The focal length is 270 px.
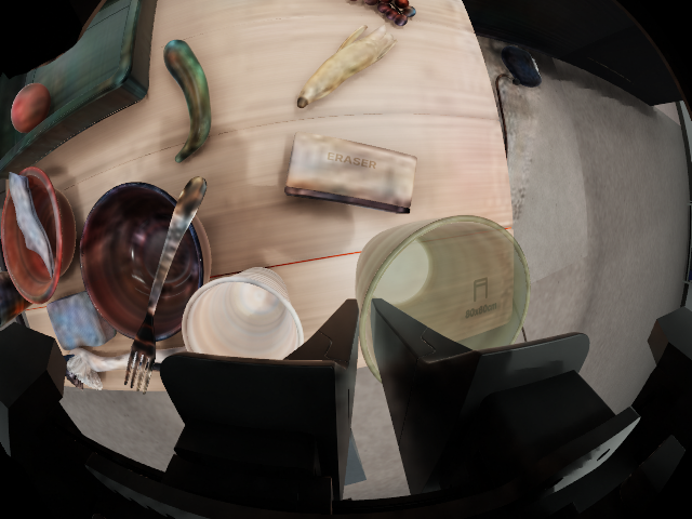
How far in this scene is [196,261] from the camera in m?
0.249

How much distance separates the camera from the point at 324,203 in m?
0.273

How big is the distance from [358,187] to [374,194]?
0.054 feet

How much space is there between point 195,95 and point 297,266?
0.212 metres

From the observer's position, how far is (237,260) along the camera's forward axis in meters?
0.266

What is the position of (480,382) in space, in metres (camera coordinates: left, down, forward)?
(-0.021, 0.019, 0.035)

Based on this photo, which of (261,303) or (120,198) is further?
(261,303)

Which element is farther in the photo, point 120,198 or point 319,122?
point 319,122

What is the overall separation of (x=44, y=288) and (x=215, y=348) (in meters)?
0.254

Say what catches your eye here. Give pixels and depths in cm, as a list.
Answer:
- curved green vegetable [188, 77]: 19.7 cm
- block eraser [380, 175]: 24.2 cm
- white cloth [41, 241]: 17.9 cm
- metal utensil [182, 214]: 17.8 cm

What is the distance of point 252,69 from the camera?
0.233 metres

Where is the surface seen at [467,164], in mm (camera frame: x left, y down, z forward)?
(-149, -116, 294)

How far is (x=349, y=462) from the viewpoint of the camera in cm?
34.5

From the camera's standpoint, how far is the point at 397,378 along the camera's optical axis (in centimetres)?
7.0

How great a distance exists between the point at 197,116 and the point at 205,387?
10.68 inches

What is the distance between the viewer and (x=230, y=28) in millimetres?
216

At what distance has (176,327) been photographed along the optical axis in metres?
0.196
